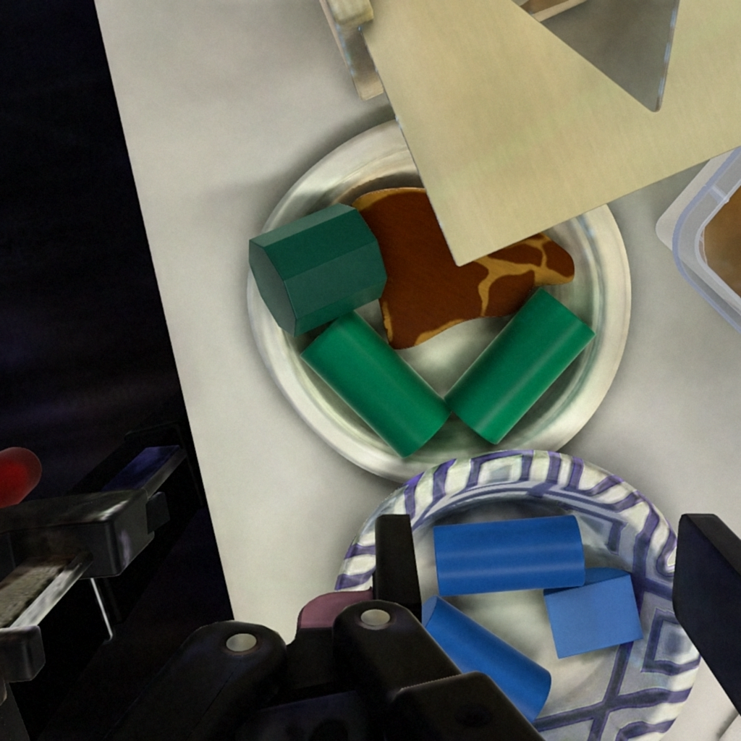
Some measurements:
[request] Quick question, how long is the blue cylinder @ <473, 559> (cm)?
[reply] 6.0 centimeters
[request] Quick question, how long is the green cylinder @ <367, 358> (cm)?
[reply] 6.0 centimeters
[request] Estimate the green cylinder @ <367, 358>'s real width, not how big it looks in the image. Report lengths in cm.
[reply] 2.9 centimeters
[request] distance camera the green cylinder @ <367, 358>
Report lengths in cm.
[reply] 33.3 centimeters
